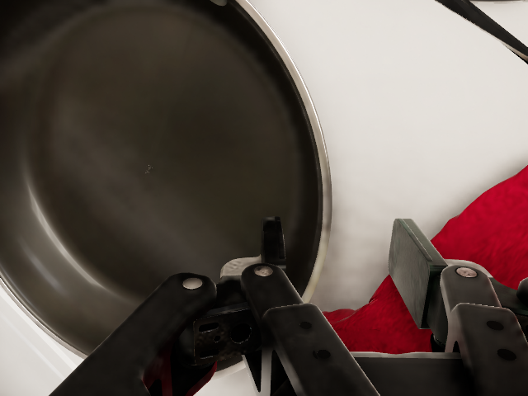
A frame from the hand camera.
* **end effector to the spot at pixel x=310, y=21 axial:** 60 mm
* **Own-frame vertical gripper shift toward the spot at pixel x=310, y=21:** up
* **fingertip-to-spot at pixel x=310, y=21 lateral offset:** left 4 mm
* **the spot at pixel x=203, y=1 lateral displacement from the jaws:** left 49 mm
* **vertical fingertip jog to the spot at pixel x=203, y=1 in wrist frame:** up 83 mm
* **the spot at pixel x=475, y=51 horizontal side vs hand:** right
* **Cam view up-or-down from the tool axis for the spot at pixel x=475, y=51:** up
